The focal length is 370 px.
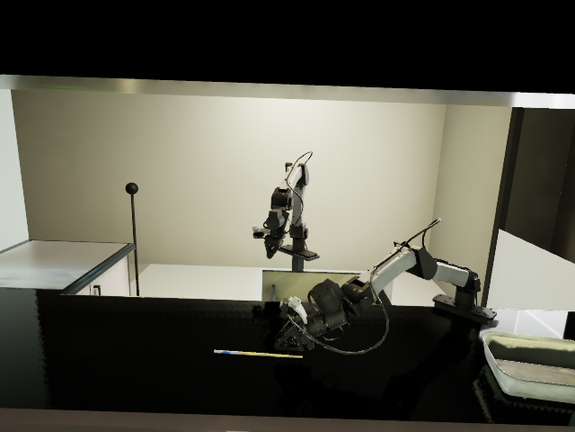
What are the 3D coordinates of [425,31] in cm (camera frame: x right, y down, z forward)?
(23.5, -31.4, 63.8)

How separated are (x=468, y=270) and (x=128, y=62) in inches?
45.06

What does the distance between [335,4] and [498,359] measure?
980mm

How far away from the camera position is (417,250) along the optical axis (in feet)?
3.434

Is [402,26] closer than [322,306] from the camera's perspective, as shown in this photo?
Yes

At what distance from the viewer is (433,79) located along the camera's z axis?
655 mm

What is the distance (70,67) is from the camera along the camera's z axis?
653 mm

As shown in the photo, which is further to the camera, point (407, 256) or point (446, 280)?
point (446, 280)

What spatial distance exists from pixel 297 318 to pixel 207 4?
29.57 inches

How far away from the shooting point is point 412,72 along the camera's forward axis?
652 millimetres

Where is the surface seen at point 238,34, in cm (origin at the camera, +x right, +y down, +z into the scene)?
(-8.4, -30.9, 64.0)

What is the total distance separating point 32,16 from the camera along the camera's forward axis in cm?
63.5

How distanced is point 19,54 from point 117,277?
4.561ft

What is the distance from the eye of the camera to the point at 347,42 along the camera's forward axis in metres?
0.642

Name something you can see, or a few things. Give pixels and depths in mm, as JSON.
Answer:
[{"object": "silver rectangular container", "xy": [521, 353], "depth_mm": 1025}]

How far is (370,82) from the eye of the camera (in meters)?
0.656

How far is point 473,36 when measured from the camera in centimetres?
63.9

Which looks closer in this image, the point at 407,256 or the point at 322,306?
the point at 322,306
